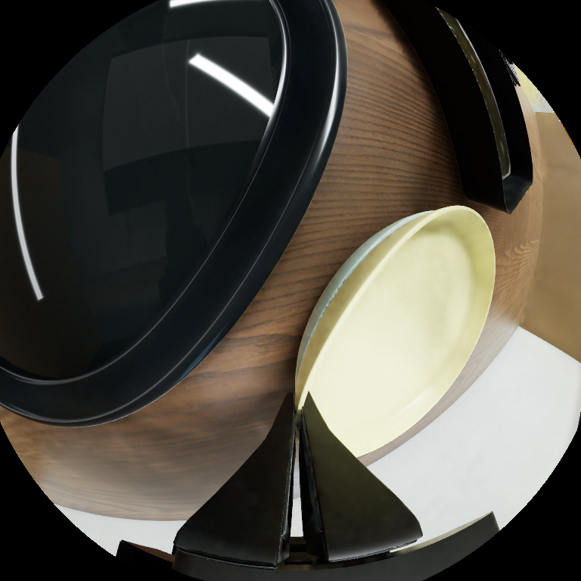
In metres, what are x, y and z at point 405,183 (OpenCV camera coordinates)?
(0.070, -0.066, 0.111)

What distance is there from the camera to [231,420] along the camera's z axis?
0.127m

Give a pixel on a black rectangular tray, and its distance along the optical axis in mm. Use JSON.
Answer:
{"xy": [476, 146], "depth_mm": 93}

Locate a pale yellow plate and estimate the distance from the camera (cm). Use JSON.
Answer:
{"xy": [422, 274], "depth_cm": 10.7}

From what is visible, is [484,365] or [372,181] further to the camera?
[484,365]

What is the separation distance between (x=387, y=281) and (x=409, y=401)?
0.143 meters

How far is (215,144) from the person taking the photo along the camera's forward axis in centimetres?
7.1

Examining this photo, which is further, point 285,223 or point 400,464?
point 400,464

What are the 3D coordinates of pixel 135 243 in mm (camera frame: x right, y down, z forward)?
(-63, -19, 73)

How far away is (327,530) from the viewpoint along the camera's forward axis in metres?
0.023

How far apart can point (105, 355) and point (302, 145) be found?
13.1 centimetres

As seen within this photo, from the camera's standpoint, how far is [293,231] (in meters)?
0.074

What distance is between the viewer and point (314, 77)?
0.197 ft

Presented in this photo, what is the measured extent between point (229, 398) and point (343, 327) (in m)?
0.082

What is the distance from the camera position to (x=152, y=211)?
71 millimetres

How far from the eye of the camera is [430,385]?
167mm

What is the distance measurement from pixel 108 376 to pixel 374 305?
14.0 centimetres

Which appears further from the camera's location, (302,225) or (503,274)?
(503,274)

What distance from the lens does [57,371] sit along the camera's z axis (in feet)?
0.228
